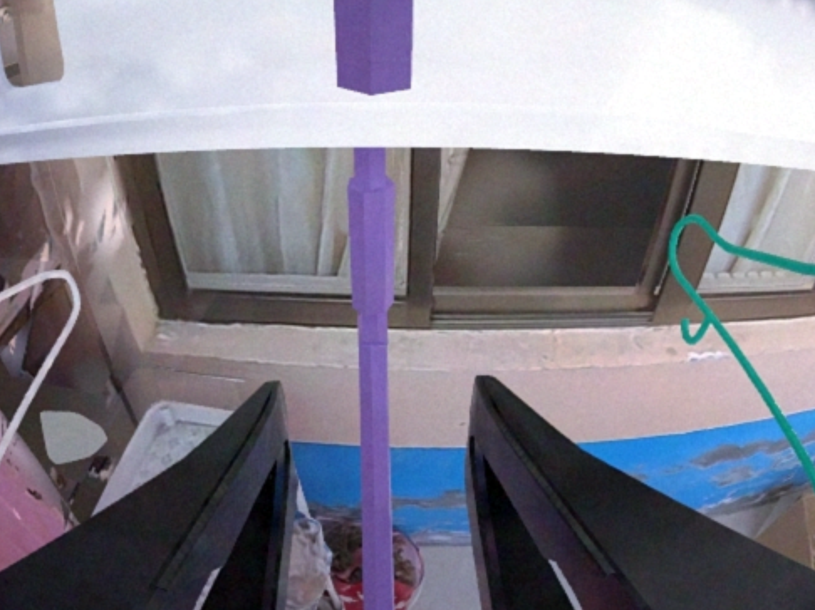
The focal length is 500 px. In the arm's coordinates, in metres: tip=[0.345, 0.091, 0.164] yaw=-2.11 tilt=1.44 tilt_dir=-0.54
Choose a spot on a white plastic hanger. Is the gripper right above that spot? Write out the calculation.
White plastic hanger: at (19, 414)
Spot straight below the gripper: (376, 585)
Gap right in the image ≈ -0.239 m
Gap up in the image ≈ 0.103 m
Image right, in the arm's axes = (cos(yaw), sin(yaw)) = (cos(-2.11), sin(-2.11)) = (-0.513, -0.858)
Image up, in the arm's axes = (-sin(yaw), cos(yaw)) = (0.858, -0.513)
Move = gap right × image right + gap up × image up = -0.239 × (-0.513, -0.858) + 0.103 × (0.858, -0.513) = (0.211, 0.152) m
Goal = tip + move = (0.345, 0.091) + (0.211, 0.152) = (0.556, 0.243) m
Distance to move = √(0.211² + 0.152²) = 0.260 m
Lined up (within 0.02 m)? 0.260 ≥ 0.02, so no
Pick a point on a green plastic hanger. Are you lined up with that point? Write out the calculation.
Green plastic hanger: at (685, 327)
Spot straight below the gripper: (376, 585)
Gap right in the image ≈ 0.219 m
Gap up in the image ≈ 0.153 m
Image right, in the arm's axes = (cos(yaw), sin(yaw)) = (cos(-2.11), sin(-2.11)) = (-0.513, -0.858)
Image up, in the arm's axes = (-sin(yaw), cos(yaw)) = (0.858, -0.513)
Move = gap right × image right + gap up × image up = 0.219 × (-0.513, -0.858) + 0.153 × (0.858, -0.513) = (0.019, -0.266) m
Goal = tip + move = (0.345, 0.091) + (0.019, -0.266) = (0.364, -0.175) m
Distance to move = √(0.019² + (-0.266)²) = 0.267 m
Lined up (within 0.02 m)? 0.267 ≥ 0.02, so no
